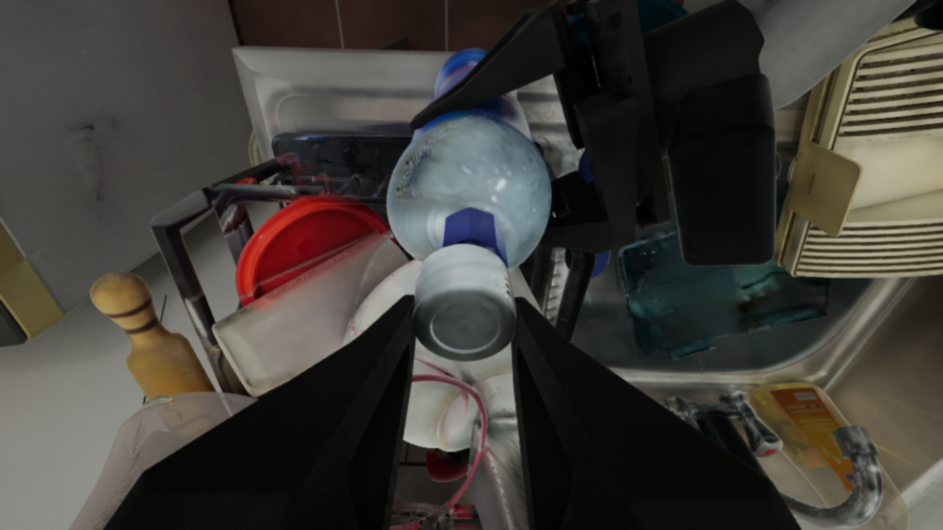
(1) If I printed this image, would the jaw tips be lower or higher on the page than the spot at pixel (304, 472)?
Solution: Higher.
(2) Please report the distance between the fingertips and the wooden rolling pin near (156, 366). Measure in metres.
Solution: Approximately 0.294 m.
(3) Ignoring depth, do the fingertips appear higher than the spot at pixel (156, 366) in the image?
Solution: Yes.
